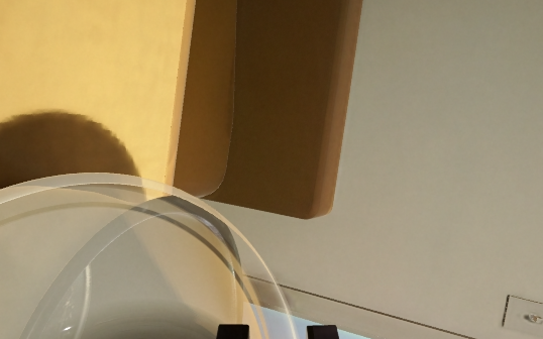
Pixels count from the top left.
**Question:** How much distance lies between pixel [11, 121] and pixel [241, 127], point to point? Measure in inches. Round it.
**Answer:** 35 in.

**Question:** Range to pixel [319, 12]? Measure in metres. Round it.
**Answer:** 1.21 m.

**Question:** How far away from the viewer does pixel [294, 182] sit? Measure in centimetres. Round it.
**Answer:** 123 cm.

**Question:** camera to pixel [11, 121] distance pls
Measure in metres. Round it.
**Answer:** 0.41 m.

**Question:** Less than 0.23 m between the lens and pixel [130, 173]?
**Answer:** No.

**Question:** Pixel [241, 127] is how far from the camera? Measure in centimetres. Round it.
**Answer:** 129 cm.

